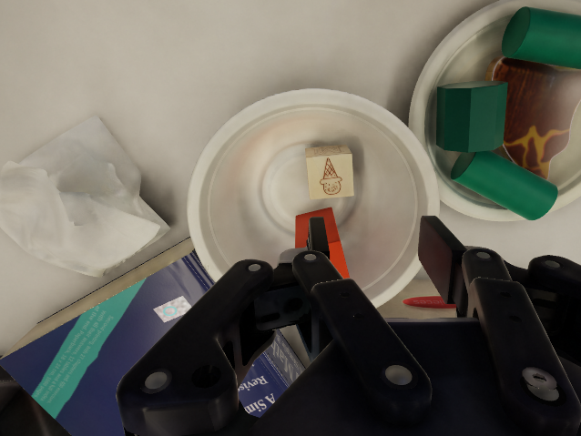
which of the spot at pixel [331, 364] and the white crumpled napkin near [94, 218] does the camera see from farther away
(A) the spot at pixel [331, 364]
(B) the white crumpled napkin near [94, 218]
Answer: B
How far is the spot at pixel [331, 364] to the wooden block near [331, 175]?
(A) 4.7 centimetres
(B) 2.5 centimetres
(C) 16.7 centimetres
(D) 8.9 centimetres
Answer: C
Could you estimate how far the green eight sided block near [472, 105] is from the camera?
(A) 39.2 centimetres
(B) 11.9 centimetres
(C) 21.6 centimetres
Answer: C
Find the distance between the wooden block near [331, 175] and the camera.
(A) 49.6 centimetres
(B) 11.5 centimetres
(C) 23.9 centimetres
(D) 102.8 centimetres
Answer: C
Looking at this photo, what's the depth of the spot at pixel [140, 333]?
(A) 41.0 centimetres
(B) 13.3 centimetres
(C) 19.3 centimetres
(D) 28.1 centimetres
Answer: D
closest to cam between the spot at pixel [496, 239] and the spot at pixel [524, 194]?
(A) the spot at pixel [496, 239]
(B) the spot at pixel [524, 194]
Answer: B
At what distance from the camera does the spot at pixel [109, 55] appear?
(A) 24.7 centimetres
(B) 39.7 centimetres
Answer: A
Tell me the distance between the green eight sided block near [472, 105] and the spot at pixel [140, 333].
(A) 27.6 centimetres
(B) 57.2 centimetres
Answer: A
